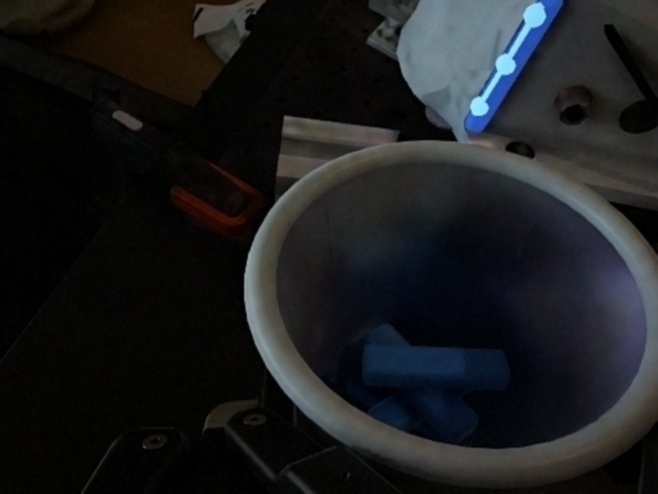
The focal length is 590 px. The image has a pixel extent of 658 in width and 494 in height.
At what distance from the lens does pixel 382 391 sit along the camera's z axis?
181 millimetres

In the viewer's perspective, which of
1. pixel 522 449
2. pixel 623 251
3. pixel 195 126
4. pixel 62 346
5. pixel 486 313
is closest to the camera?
pixel 522 449

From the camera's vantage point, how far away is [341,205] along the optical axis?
15.1 centimetres

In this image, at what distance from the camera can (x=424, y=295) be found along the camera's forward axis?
0.598ft

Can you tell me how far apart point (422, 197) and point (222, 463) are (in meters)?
0.086

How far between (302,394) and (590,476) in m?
0.231

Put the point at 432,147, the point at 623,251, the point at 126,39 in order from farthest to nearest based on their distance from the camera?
the point at 126,39 > the point at 432,147 > the point at 623,251

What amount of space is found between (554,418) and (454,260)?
0.050 metres

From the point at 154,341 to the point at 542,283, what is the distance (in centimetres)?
19.6

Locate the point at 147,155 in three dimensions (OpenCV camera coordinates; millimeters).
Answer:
(-98, -49, 317)

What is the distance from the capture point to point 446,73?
0.303 metres

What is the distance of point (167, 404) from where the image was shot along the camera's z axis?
27.0 cm

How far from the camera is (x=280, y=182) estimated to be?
0.288m

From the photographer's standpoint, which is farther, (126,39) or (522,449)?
(126,39)

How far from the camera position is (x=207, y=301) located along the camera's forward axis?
0.997 feet

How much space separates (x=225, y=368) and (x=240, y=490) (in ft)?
0.580

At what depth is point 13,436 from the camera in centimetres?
25.3

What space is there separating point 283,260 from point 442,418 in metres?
0.063

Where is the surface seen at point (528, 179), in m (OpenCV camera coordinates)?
(0.050, -0.017, 0.147)

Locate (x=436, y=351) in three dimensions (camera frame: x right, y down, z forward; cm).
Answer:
(3.0, 2.9, 16.2)

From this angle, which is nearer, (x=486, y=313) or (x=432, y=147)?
(x=432, y=147)

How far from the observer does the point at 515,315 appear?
0.169 metres

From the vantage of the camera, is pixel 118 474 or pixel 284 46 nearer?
pixel 118 474
